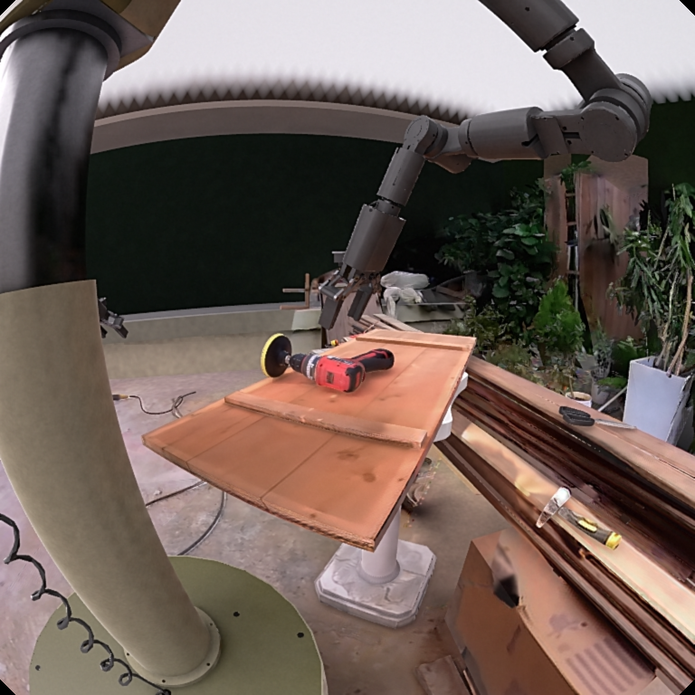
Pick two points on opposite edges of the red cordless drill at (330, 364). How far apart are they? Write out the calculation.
Real size ≈ 23.0 cm
Opposite edges: (261, 355), (373, 371)
Size in pixels = sqrt((373 - 261)^2 + (371 - 355)^2) = 113 px
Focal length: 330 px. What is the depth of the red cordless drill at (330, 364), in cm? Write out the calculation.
Depth = focal length * real size / size in pixels = 330 * 23.0 / 113 = 67.2 cm
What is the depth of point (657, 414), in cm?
104.9
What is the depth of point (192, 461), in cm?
36.8
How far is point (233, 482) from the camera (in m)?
0.332
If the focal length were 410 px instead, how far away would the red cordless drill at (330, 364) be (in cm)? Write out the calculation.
Depth = focal length * real size / size in pixels = 410 * 23.0 / 113 = 83.5 cm
